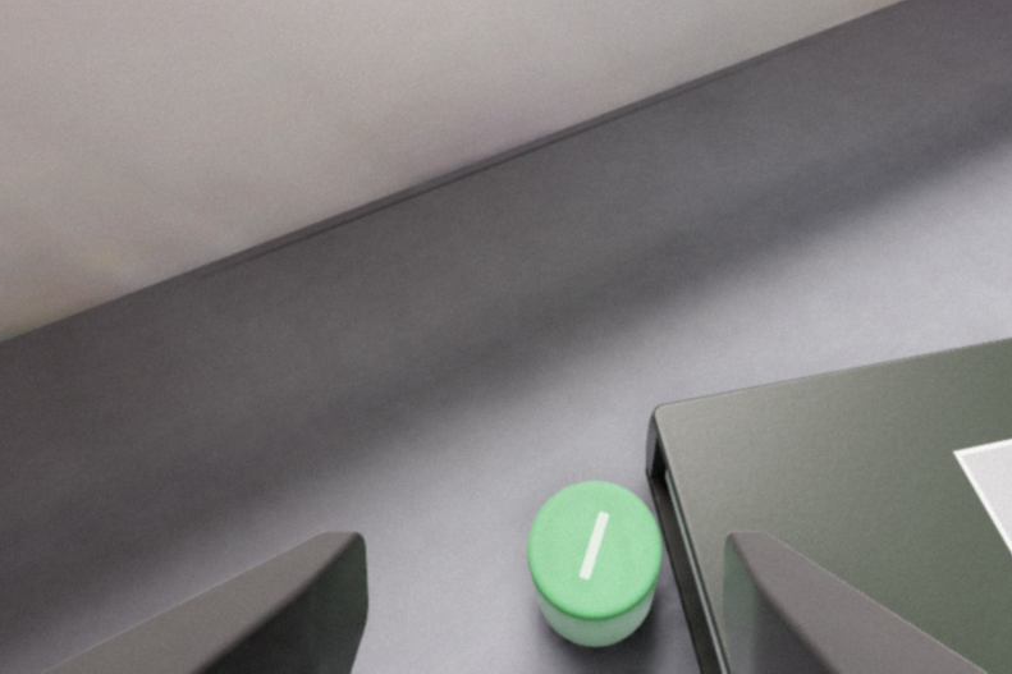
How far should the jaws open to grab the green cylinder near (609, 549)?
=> Looks like 2.7 cm.
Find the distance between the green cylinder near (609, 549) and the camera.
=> About 14.5 cm from the camera.
